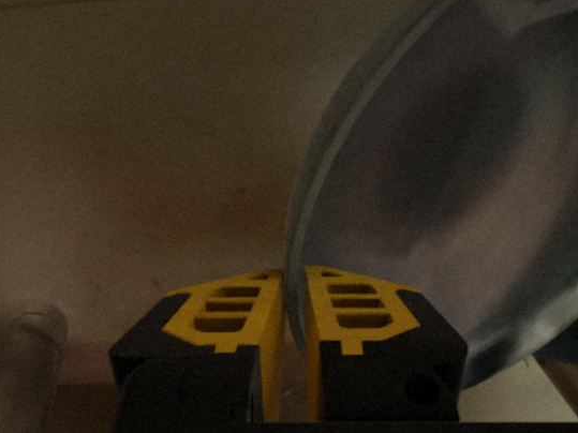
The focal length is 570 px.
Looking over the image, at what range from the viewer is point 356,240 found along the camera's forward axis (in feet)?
0.673

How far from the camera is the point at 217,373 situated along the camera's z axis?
8.7cm

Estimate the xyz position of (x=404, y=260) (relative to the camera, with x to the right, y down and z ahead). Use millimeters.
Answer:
(45, 17, 224)

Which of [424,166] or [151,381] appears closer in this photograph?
[151,381]

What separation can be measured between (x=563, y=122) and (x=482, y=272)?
68 millimetres

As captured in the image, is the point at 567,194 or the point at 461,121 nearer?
the point at 461,121

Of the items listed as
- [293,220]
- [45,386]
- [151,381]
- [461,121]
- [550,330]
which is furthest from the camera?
[45,386]

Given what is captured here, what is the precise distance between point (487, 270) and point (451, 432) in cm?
17.5

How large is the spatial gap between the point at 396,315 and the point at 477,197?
0.419 feet

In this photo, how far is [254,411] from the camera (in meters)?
0.092

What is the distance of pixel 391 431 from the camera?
3.01 inches

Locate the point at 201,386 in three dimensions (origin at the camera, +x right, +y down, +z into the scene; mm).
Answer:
(-13, 25, 84)

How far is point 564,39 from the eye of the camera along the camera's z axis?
0.196 meters

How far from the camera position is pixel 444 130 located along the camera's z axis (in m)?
0.198

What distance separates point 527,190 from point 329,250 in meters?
0.094

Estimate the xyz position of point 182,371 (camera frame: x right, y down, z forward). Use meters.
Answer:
(-0.016, 0.024, 0.088)

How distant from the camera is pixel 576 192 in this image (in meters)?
0.233

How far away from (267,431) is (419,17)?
0.089 metres

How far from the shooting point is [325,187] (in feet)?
0.595

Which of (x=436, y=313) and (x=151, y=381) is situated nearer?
(x=151, y=381)

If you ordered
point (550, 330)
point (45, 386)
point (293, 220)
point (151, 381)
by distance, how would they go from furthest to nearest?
1. point (45, 386)
2. point (550, 330)
3. point (293, 220)
4. point (151, 381)

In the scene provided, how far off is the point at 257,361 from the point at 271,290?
38 mm

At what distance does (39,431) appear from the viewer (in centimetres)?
34.6
